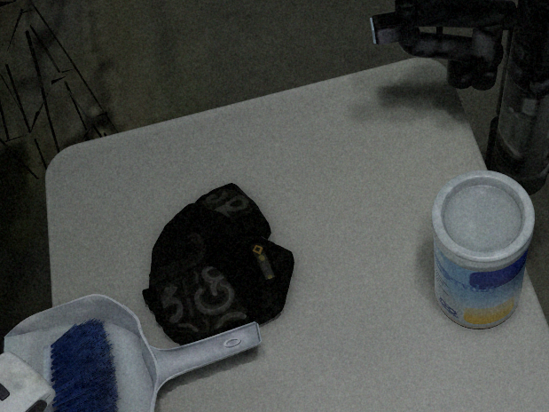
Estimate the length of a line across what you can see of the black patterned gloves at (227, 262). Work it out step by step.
Actual size ≈ 18.1 cm
Edges: (155, 317), (271, 231)
Size in the image = √((271 − 155)² + (317 − 231)²) = 144 px
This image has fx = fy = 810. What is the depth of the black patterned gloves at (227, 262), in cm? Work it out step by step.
Depth = focal length × actual size ÷ size in the image = 810 × 18.1 ÷ 144 = 101.8 cm
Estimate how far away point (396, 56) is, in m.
2.328
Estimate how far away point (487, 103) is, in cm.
222.5
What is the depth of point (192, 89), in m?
2.316
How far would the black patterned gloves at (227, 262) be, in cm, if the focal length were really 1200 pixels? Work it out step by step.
Depth = focal length × actual size ÷ size in the image = 1200 × 18.1 ÷ 144 = 150.8 cm
